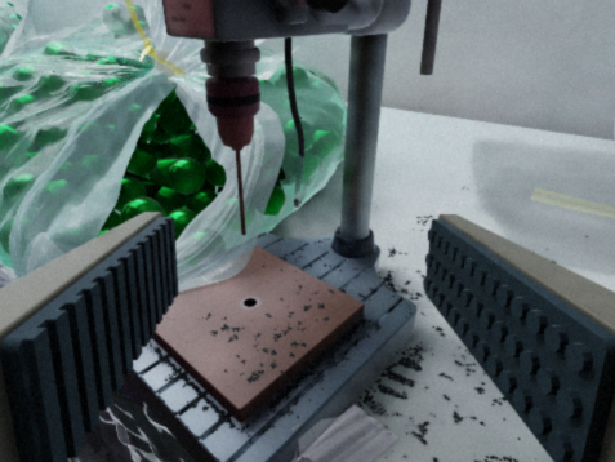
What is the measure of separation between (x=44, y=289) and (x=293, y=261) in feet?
0.954

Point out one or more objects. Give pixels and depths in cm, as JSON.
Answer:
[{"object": "black bench drill press", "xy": [201, 13], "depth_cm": 16.8}, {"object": "green bauble", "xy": [183, 177], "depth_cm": 40.7}, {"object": "black power cord", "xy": [289, 54], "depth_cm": 32.7}, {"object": "brown plate", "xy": [237, 367], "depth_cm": 23.0}]

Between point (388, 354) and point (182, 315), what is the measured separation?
0.456ft

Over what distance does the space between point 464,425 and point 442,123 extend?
2.228 ft

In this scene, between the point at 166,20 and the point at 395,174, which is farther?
the point at 395,174

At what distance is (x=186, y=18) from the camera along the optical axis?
0.577 ft

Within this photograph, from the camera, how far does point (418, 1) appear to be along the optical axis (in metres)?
0.798

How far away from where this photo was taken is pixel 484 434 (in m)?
0.234

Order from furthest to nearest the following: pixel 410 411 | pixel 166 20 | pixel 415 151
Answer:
pixel 415 151, pixel 410 411, pixel 166 20

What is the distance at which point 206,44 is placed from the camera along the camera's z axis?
188 millimetres

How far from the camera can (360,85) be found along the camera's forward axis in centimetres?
28.3

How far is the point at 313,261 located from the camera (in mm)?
342

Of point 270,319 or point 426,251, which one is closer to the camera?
point 270,319

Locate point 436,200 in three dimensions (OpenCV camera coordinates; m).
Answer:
(0.157, -0.037, 0.498)

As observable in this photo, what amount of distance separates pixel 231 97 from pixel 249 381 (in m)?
0.148

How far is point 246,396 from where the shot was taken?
0.698 feet

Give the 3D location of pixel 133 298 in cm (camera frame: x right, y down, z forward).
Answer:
(-2.9, 1.1, 6.9)

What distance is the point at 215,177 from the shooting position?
427 mm
